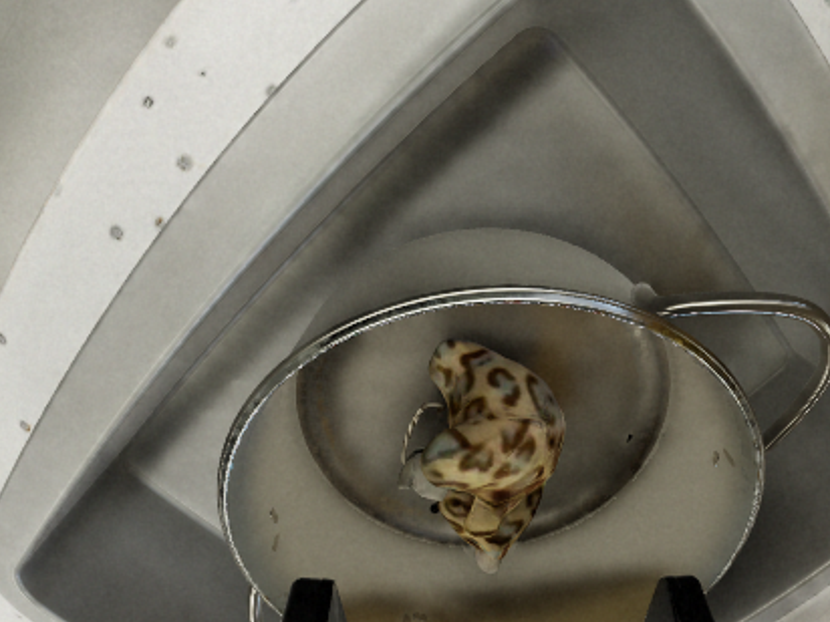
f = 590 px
Q: In order to align with pixel (x=804, y=262), should the arm translate left or right?
A: right
Q: Up or down, in the image from the gripper's camera, to point the fingers at pixel (x=804, y=262)?
A: up
